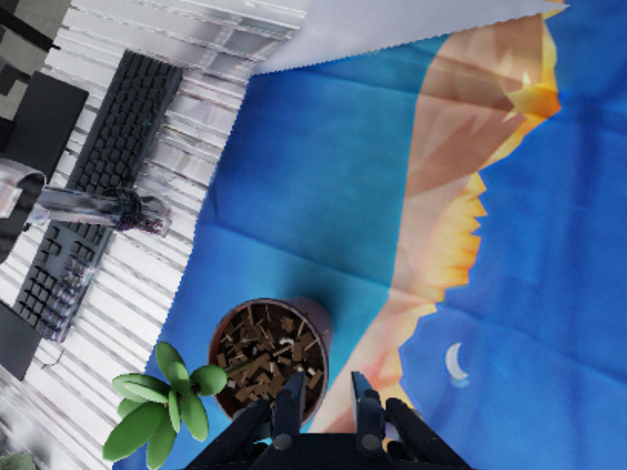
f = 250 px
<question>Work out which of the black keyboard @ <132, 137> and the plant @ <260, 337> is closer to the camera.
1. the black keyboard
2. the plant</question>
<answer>2. the plant</answer>
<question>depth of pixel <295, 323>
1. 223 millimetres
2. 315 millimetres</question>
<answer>1. 223 millimetres</answer>
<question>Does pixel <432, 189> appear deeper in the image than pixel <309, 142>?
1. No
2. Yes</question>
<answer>1. No</answer>
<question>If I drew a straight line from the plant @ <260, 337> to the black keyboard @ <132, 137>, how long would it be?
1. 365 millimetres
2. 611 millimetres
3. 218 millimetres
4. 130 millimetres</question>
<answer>1. 365 millimetres</answer>
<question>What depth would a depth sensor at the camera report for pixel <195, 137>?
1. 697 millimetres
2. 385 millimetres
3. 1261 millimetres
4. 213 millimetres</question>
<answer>2. 385 millimetres</answer>
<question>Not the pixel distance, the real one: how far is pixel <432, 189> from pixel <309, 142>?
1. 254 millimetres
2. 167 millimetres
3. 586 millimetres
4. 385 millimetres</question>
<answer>2. 167 millimetres</answer>
